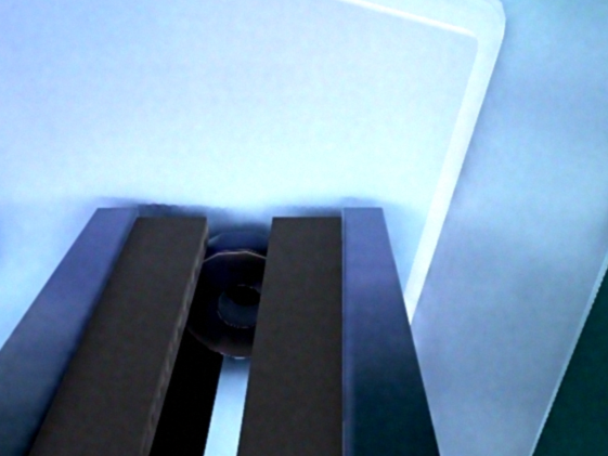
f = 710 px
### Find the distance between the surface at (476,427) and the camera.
9.8 centimetres

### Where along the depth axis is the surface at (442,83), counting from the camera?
7.5 centimetres

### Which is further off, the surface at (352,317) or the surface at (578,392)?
The surface at (578,392)

